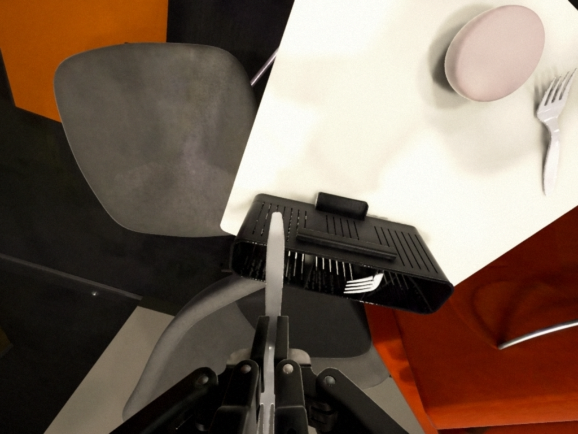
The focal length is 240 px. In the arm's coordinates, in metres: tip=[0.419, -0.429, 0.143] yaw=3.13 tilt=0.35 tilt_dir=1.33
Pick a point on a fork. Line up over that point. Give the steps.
Fork: pixel (547, 116)
Spot straight below the gripper: (294, 187)
Gap right in the image ≈ 0.287 m
Gap up in the image ≈ 0.098 m
Image right, in the arm's axes = (cos(yaw), sin(yaw)) = (cos(3.13), sin(3.13)) = (-1.000, 0.012)
Image up, in the arm's axes = (-sin(yaw), cos(yaw)) = (-0.012, -1.000)
Move = gap right * image right + gap up * image up = 0.287 * (-1.000, 0.012) + 0.098 * (-0.012, -1.000) = (-0.288, -0.095) m
Goal = tip + move = (0.419, -0.429) + (-0.288, -0.095) = (0.131, -0.524) m
Distance to move = sqrt((-0.288)^2 + (-0.095)^2) = 0.303 m
Lined up before the move (within 0.02 m)? 0.303 >= 0.02, so no
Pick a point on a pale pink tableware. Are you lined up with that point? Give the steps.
Pale pink tableware: pixel (473, 67)
Spot straight below the gripper: (294, 187)
Gap right in the image ≈ 0.169 m
Gap up in the image ≈ 0.146 m
Image right, in the arm's axes = (cos(yaw), sin(yaw)) = (cos(3.13), sin(3.13)) = (-1.000, 0.012)
Image up, in the arm's axes = (-sin(yaw), cos(yaw)) = (-0.012, -1.000)
Move = gap right * image right + gap up * image up = 0.169 * (-1.000, 0.012) + 0.146 * (-0.012, -1.000) = (-0.171, -0.144) m
Goal = tip + move = (0.419, -0.429) + (-0.171, -0.144) = (0.248, -0.573) m
Distance to move = sqrt((-0.171)^2 + (-0.144)^2) = 0.224 m
Lined up (within 0.02 m)? 0.224 >= 0.02, so no
